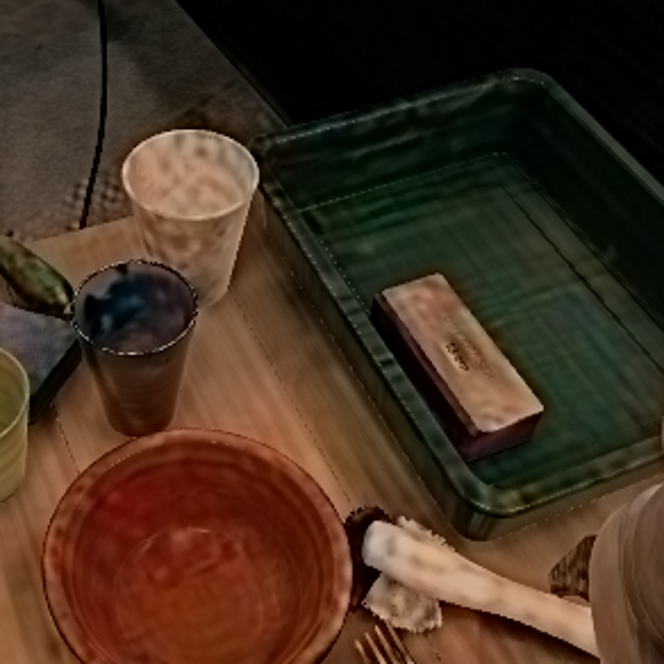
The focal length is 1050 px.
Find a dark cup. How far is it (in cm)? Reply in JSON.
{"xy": [135, 362], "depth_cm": 60.1}
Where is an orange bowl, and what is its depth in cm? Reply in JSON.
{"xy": [192, 565], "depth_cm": 61.9}
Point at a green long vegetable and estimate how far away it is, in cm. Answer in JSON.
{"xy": [51, 289], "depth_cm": 73.1}
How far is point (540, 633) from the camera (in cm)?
59.9
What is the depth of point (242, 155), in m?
0.708
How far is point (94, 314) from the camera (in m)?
0.652
